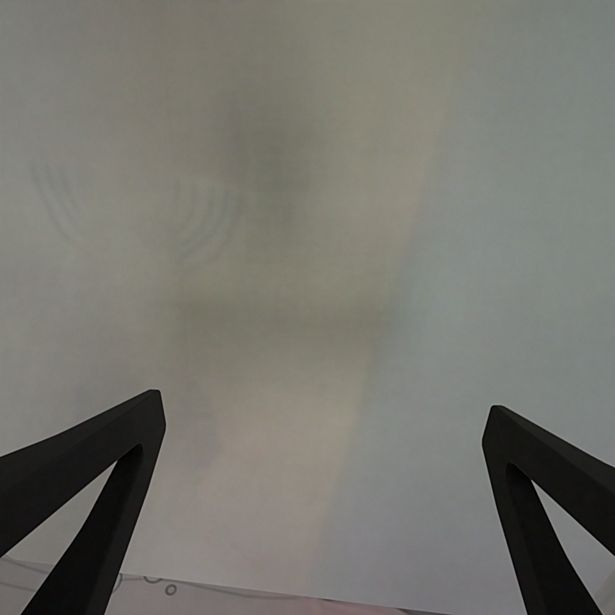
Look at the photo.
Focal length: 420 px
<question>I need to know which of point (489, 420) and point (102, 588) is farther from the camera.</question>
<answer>Point (489, 420) is more distant.</answer>
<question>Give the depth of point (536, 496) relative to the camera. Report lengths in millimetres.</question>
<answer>98 mm.</answer>
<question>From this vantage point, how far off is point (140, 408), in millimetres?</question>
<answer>101 mm, roughly.</answer>
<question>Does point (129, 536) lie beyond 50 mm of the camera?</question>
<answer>yes</answer>
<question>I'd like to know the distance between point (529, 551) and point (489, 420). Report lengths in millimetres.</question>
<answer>roughly 31 mm</answer>
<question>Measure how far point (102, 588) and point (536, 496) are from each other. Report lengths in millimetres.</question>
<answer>Close to 99 mm.</answer>
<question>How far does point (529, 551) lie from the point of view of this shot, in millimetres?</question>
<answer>90 mm or so.</answer>
